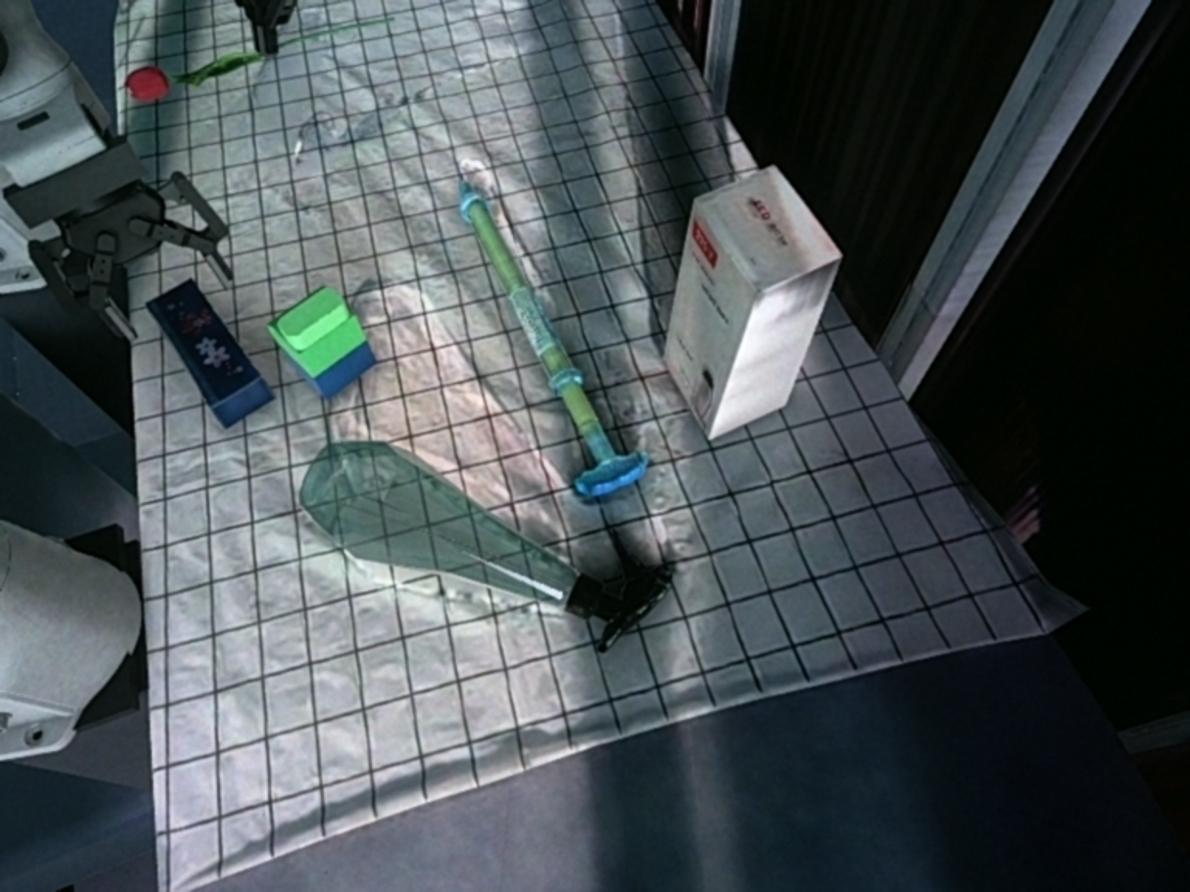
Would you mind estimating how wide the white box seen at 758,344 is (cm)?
12.3 cm
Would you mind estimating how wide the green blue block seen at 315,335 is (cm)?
7.1 cm
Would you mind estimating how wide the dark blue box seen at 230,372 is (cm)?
5.3 cm
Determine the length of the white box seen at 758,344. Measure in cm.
23.3 cm
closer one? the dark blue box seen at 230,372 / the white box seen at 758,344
the white box
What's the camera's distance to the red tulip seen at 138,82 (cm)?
89.8 cm
